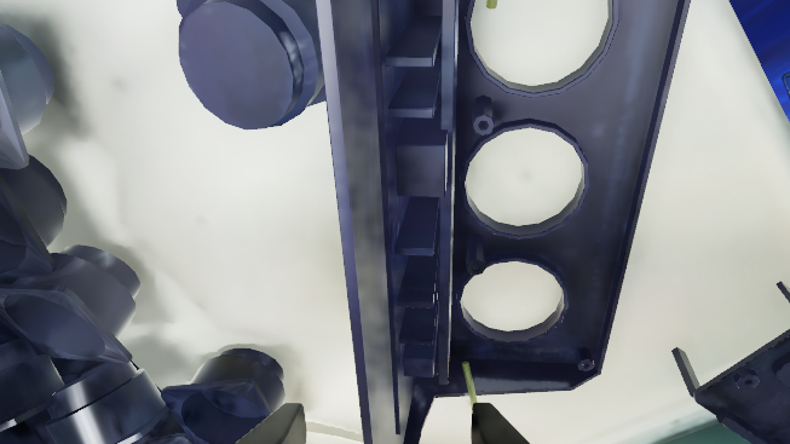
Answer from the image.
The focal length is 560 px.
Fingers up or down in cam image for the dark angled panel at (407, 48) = up
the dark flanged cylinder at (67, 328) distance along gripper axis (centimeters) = 9
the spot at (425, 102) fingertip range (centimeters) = 7
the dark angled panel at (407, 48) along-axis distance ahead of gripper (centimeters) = 5
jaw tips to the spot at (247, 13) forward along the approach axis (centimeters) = 6
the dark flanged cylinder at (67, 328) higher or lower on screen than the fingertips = higher
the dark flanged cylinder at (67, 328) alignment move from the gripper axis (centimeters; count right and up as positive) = (-14, -5)
